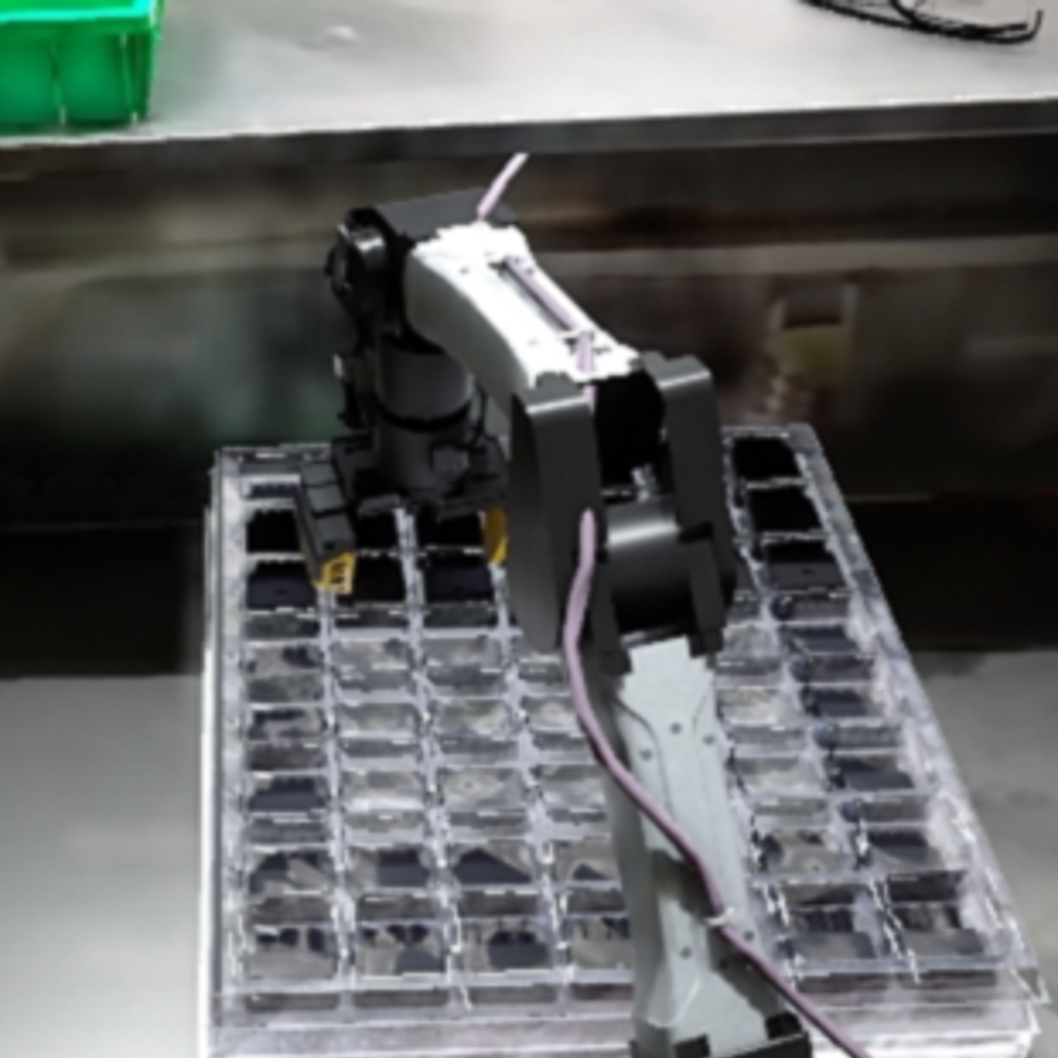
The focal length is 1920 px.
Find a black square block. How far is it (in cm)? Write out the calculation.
Pixel: (817, 568)
Endpoints: (764, 564), (838, 564)
Span in pixels = 838 - 764 = 74 px
Physical span ≈ 4.9 cm
Distance = focal length · physical span / span in pixels = 1920 · 4.9 / 74 = 127.1 cm
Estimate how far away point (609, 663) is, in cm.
87.8
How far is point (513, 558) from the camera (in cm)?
91.6
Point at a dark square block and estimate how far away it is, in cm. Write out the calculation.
Pixel: (445, 578)
Endpoints: (420, 578), (490, 578)
Span in pixels = 490 - 420 = 70 px
Physical span ≈ 4.7 cm
Distance = focal length · physical span / span in pixels = 1920 · 4.7 / 70 = 128.9 cm
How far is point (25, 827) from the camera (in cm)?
125.7
